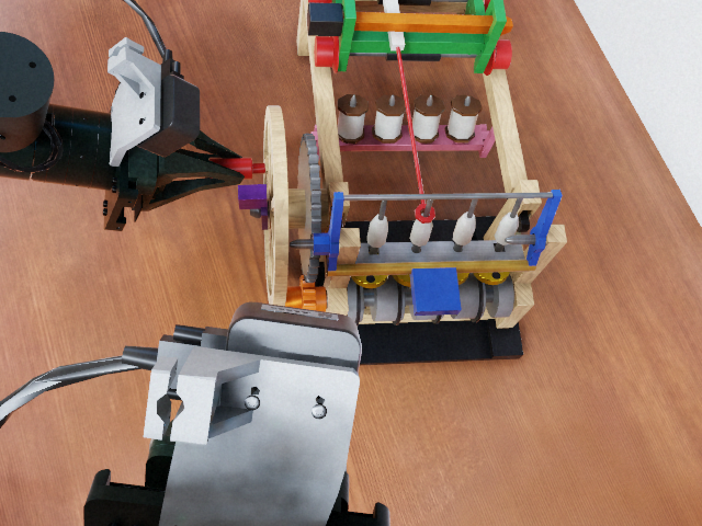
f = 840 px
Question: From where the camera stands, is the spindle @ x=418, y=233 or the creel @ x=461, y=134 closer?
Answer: the spindle

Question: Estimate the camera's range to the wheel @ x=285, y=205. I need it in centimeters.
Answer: 55.5 cm

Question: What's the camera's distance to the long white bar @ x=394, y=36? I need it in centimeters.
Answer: 64.2 cm

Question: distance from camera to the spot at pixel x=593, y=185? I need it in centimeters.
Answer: 78.5 cm

